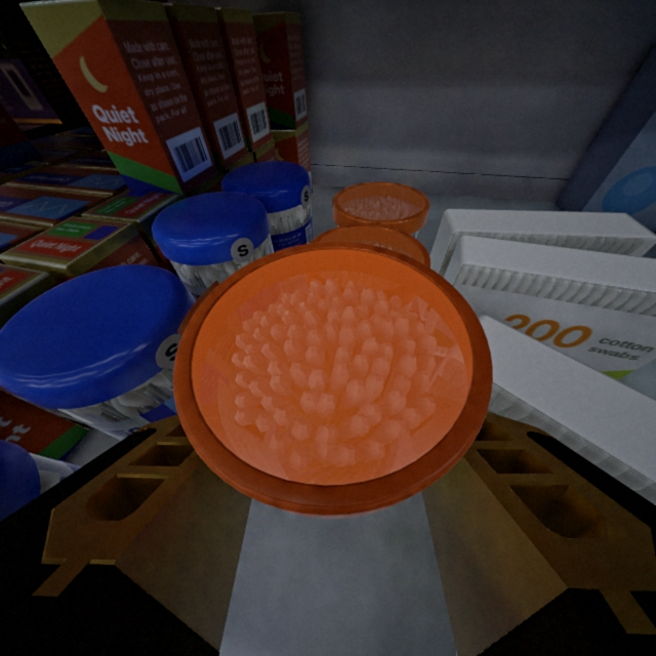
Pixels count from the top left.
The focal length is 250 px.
The distance between the lens and the point at <611, 363> is 13.9 cm.
Measured from the camera, the farther of the point at <354, 74> and the point at <341, 581> is the point at <354, 74>.
The estimated depth of the point at <372, 648> from the camera is 9.8 cm.
The camera sees the point at <230, 632> at a depth of 10.2 cm.
